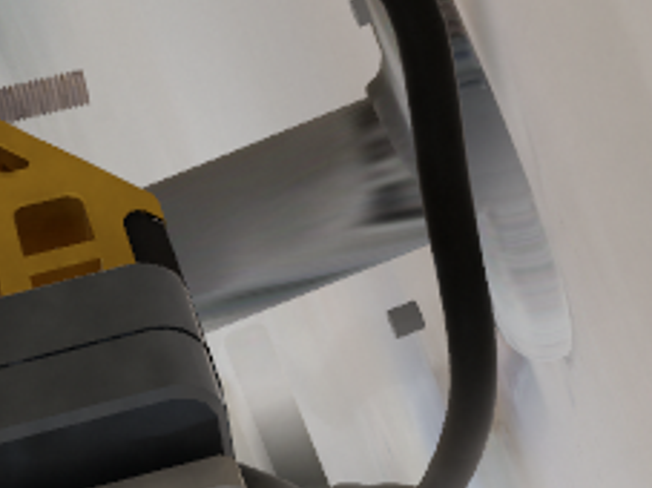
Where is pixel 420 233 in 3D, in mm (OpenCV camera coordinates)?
(15, -2, 758)

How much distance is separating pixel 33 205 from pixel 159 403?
101 mm

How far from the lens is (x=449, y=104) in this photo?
2.332 ft

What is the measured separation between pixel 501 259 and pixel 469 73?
0.029 meters

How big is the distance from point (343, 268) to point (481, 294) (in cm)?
2.9

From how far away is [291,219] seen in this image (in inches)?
29.65

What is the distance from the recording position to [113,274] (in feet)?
2.030

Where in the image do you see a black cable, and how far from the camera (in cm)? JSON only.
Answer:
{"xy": [458, 265], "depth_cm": 73.4}

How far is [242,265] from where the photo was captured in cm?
75.4

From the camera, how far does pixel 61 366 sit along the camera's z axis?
0.610 m

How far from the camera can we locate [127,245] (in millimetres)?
694

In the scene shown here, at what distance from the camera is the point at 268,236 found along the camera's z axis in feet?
2.472

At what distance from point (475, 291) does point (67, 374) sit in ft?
0.466

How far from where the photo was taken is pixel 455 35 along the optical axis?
730mm

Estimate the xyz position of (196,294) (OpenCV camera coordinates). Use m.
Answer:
(-0.020, 0.008, 0.755)
